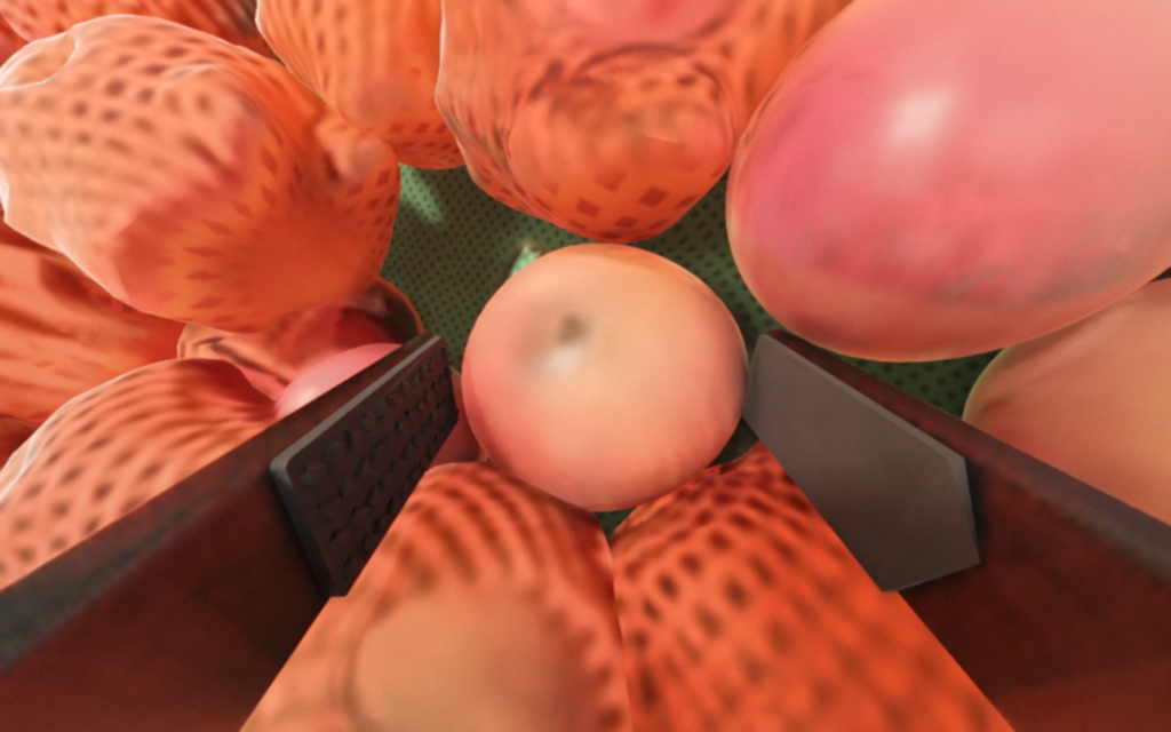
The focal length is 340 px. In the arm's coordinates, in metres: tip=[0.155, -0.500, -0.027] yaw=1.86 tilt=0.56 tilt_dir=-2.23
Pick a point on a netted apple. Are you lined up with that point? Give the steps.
Netted apple: at (156, 114)
Where the gripper would land: (645, 378)
Error right in the picture ≈ -0.089 m
Error up in the picture ≈ 0.061 m
Picture right, in the arm's axes = (cos(yaw), sin(yaw)) = (cos(1.86), sin(1.86)) = (-0.285, 0.958)
Picture up, in the arm's axes = (-sin(yaw), cos(yaw)) = (-0.958, -0.285)
Move = error right × picture right + error up × picture up = -0.089 × (-0.285, 0.958) + 0.061 × (-0.958, -0.285) = (-0.033, -0.103) m
Target = tip + move = (0.155, -0.500) + (-0.033, -0.103) = (0.122, -0.603) m
Distance to move = √((-0.033)² + (-0.103)²) = 0.108 m
Lined up (within 0.02 m)? 0.108 ≥ 0.02, so no
